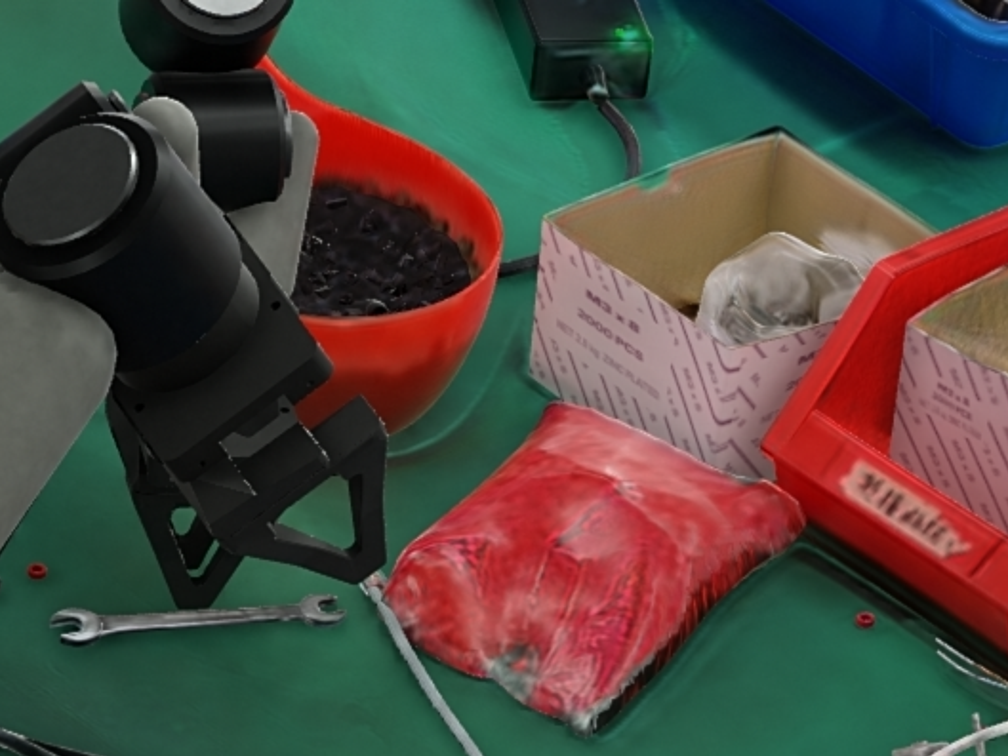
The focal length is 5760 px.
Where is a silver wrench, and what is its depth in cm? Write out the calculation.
Position in the image: (124, 623)
Opposite edges: (80, 627), (346, 611)
Span in pixels = √((346 − 80)² + (627 − 611)²) = 266 px
Physical span ≈ 11.3 cm
Distance from the camera = focal length × physical span ÷ span in pixels = 5760 × 11.3 ÷ 266 = 244.7 cm
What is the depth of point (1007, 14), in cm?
274.1
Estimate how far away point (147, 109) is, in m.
1.844
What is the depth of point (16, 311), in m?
1.761
